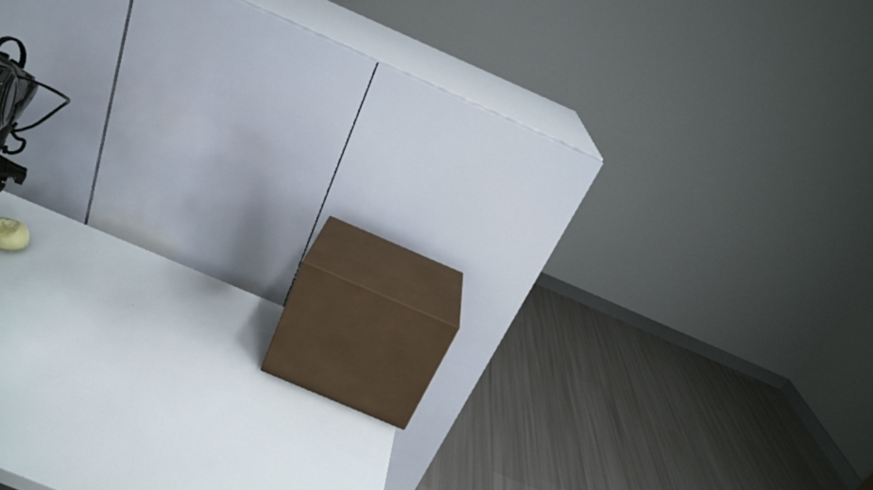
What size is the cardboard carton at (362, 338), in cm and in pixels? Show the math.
Actual size ≈ 28.9 cm
Opposite edges: (336, 402), (401, 246)
Apparent size = sqrt((401 - 336)^2 + (402 - 246)^2) = 169 px
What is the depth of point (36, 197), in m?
1.345
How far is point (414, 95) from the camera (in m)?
1.167
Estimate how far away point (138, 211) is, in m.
1.329
